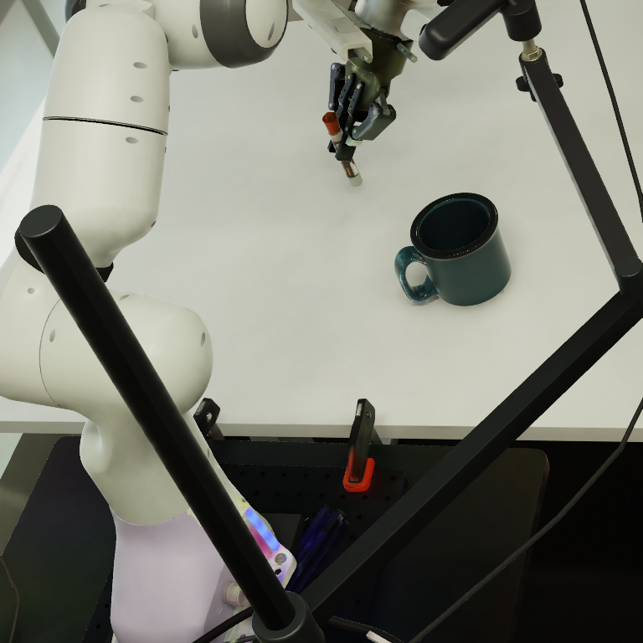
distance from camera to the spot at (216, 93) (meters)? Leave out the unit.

2.32

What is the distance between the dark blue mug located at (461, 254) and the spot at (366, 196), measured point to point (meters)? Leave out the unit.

0.29

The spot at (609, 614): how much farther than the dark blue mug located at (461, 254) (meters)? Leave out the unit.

0.71

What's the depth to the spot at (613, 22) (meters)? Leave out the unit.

2.14

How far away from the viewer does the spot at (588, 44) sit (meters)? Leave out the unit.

2.13

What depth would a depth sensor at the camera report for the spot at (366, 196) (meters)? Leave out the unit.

2.06

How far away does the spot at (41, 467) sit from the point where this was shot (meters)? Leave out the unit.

2.53

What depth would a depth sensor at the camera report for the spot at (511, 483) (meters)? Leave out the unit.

1.66

